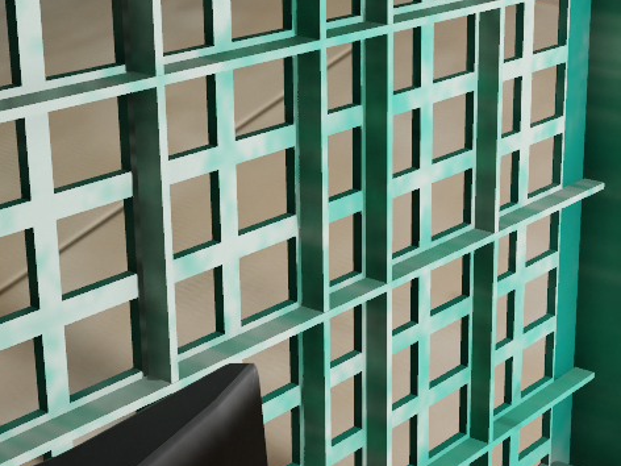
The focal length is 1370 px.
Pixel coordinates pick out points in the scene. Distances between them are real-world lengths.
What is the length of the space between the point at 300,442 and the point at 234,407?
197 mm

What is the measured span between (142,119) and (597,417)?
210 mm

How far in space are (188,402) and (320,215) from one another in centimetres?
18.1

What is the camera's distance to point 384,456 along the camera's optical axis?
33.1cm

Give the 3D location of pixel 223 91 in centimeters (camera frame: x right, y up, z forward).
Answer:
(-1.7, 2.8, 27.2)

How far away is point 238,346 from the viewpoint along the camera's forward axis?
285 mm

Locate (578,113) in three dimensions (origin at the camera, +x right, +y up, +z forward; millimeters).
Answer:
(76, 34, 382)

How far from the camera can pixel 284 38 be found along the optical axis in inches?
11.10

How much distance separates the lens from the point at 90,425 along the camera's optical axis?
256mm

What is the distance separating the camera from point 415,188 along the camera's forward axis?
32.8cm

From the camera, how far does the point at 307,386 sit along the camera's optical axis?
310mm

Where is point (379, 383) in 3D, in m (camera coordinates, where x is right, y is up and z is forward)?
(0.016, -0.036, 0.326)

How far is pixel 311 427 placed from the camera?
0.313m

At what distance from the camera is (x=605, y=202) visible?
389 mm

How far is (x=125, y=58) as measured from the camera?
0.827 ft
